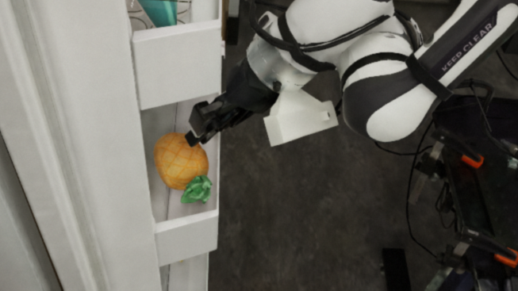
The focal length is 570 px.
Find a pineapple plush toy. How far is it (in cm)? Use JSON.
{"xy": [173, 172], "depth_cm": 84.8}
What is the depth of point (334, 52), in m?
0.681
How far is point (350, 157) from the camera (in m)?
2.122
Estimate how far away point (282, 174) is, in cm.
203.7
